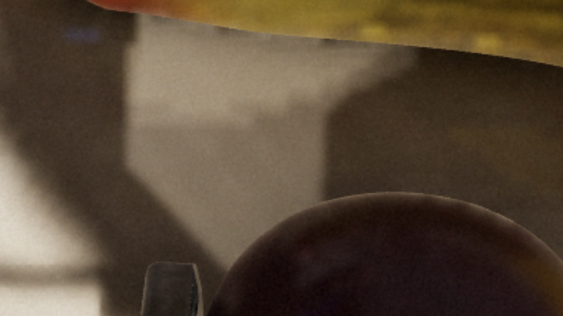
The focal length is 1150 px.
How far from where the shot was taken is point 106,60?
0.608ft

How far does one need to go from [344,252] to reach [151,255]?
2.61 inches

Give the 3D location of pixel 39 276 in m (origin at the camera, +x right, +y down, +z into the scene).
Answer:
(-0.041, 0.020, 0.196)

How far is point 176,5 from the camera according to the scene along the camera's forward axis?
16.2cm

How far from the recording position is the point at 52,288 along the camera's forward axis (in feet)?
0.646

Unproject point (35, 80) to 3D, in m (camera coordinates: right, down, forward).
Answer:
(-0.040, -0.013, 0.186)

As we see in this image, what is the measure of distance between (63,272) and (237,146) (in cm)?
3.7

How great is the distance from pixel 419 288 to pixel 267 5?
0.155 feet

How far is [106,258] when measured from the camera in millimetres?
196

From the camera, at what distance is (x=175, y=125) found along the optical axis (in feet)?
0.622

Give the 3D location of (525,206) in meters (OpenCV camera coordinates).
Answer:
(0.041, 0.008, 0.199)

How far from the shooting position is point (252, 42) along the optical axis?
0.612 feet

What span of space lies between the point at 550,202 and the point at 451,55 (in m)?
0.031

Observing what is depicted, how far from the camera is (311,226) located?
0.470ft

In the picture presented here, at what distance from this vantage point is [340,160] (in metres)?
0.194

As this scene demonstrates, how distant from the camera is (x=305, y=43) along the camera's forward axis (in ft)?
0.614

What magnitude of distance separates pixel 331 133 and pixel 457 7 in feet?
0.139
